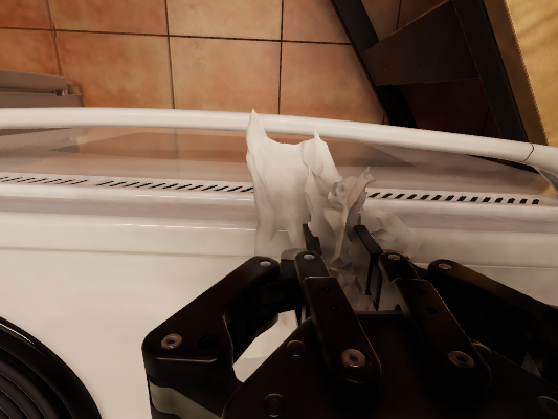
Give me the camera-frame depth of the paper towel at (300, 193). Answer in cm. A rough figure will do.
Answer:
16 centimetres
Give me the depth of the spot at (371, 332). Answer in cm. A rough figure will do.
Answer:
9 centimetres
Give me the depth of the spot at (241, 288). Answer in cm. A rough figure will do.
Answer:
10 centimetres
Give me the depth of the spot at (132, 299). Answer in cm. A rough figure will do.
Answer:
19 centimetres
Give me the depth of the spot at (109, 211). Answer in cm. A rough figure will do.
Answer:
18 centimetres
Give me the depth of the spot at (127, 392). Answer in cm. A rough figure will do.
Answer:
22 centimetres
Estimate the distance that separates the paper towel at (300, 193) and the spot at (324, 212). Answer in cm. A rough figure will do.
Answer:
3 centimetres
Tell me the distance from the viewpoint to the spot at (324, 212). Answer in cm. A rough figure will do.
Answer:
14 centimetres
